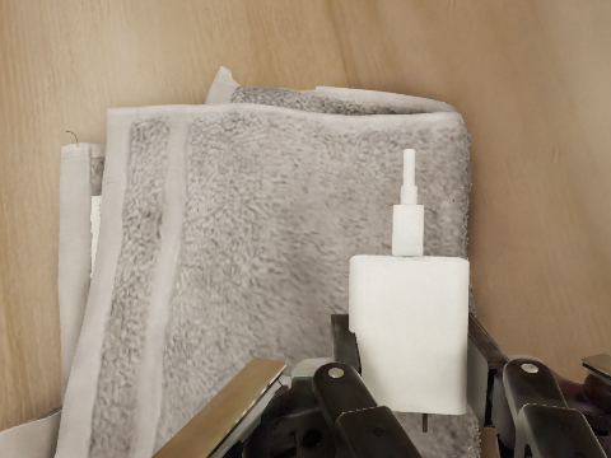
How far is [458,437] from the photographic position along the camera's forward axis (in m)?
0.188

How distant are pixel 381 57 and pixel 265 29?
0.061 meters

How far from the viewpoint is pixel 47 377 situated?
0.705 feet

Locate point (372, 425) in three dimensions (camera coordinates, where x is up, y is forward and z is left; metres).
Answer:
(-0.039, 0.095, -0.013)

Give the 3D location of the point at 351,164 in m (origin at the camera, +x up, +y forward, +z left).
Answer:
(0.029, 0.217, -0.021)

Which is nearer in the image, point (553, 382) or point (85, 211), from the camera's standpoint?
point (553, 382)

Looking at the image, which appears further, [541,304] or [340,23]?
[340,23]

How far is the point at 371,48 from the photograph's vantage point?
9.51 inches

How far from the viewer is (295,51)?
9.49 inches

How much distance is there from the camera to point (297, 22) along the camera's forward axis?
24.4 cm

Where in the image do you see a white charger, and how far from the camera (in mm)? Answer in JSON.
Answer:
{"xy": [420, 314], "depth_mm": 146}

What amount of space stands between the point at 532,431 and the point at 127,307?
16.2 cm

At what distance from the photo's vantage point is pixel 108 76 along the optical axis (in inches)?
9.40

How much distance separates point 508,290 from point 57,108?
233 mm

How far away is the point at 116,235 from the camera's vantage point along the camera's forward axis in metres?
0.211

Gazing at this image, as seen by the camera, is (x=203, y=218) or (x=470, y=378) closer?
(x=470, y=378)

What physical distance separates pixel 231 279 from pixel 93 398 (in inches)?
2.85

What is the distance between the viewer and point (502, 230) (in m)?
0.226
